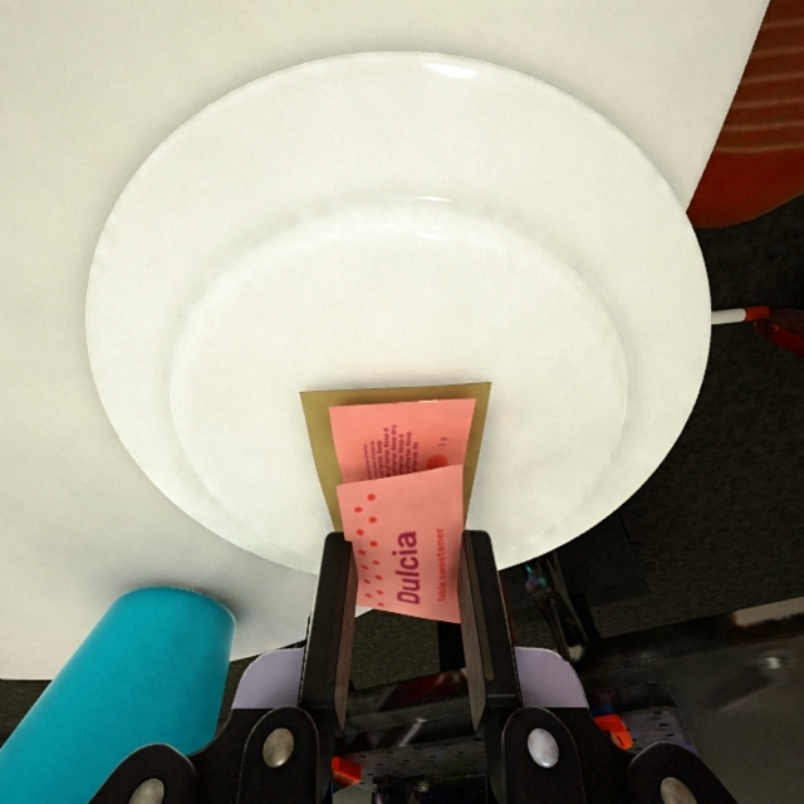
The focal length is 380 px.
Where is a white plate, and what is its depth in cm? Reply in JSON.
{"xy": [229, 283], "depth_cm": 8.8}
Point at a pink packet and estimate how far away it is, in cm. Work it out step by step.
Location: (386, 518)
Edge pixels: (355, 561), (460, 543)
Size in pixels = sqrt((460 - 355)^2 + (561 - 543)^2) = 107 px
Real size: about 2.8 cm
Distance from the camera = focal length * real size / size in pixels = 380 * 2.8 / 107 = 9.9 cm
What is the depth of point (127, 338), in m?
0.104
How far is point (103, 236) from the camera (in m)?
0.092
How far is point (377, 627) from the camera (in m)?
1.723
